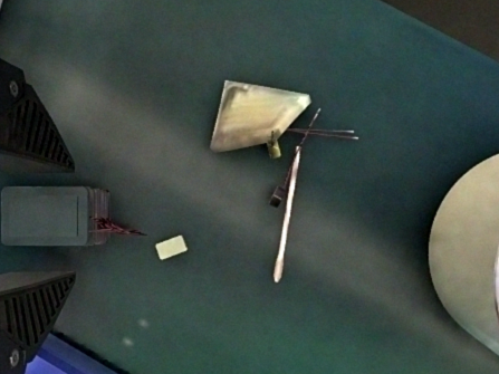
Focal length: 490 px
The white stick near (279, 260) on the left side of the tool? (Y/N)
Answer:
N
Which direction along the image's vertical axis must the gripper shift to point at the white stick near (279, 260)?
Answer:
down
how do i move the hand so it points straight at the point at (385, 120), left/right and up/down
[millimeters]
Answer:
right by 145 mm / up by 46 mm
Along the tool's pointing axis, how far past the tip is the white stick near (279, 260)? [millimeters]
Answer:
22 mm
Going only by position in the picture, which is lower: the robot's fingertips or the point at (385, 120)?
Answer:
the robot's fingertips
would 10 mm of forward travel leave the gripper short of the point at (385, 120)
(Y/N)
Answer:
Y
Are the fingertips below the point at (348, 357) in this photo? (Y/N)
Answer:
N
